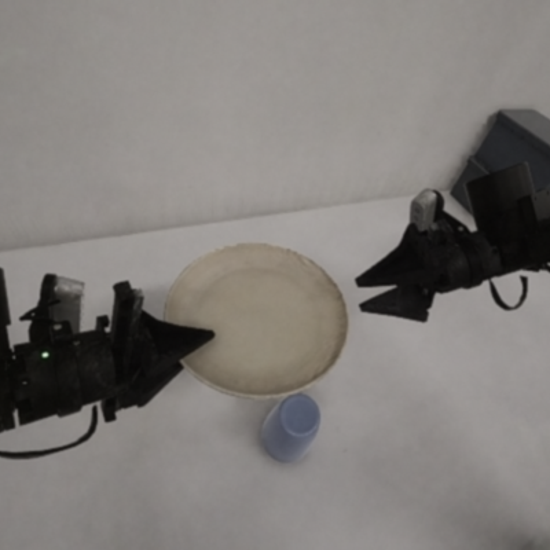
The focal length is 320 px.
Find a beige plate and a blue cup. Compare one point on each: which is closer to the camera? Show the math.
Beige plate: pixel (261, 347), depth ≈ 33.8 cm
Blue cup: pixel (288, 436), depth ≈ 40.4 cm
Compare the depths: 33.8 < 40.4
Answer: beige plate
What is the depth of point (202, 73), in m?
0.506
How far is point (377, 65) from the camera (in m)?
0.617
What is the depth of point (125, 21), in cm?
42.3
